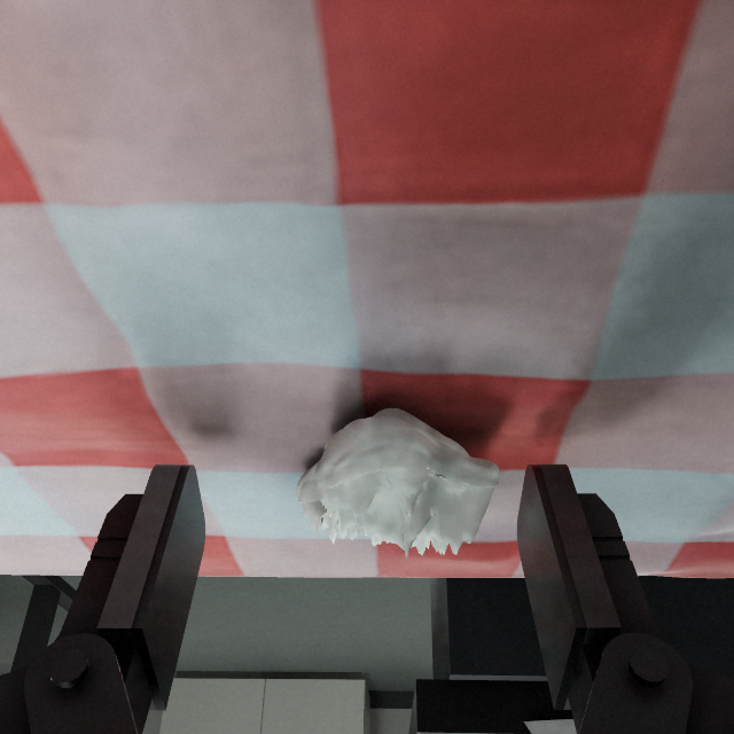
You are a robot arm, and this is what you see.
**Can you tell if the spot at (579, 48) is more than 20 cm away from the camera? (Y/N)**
N.

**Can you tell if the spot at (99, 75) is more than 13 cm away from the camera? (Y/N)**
N.

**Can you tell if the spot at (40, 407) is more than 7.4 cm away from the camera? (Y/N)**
Y.

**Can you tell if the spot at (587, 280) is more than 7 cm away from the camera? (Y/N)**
Y.

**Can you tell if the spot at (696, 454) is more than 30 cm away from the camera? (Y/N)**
N.

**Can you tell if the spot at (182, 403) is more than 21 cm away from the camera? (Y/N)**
N.

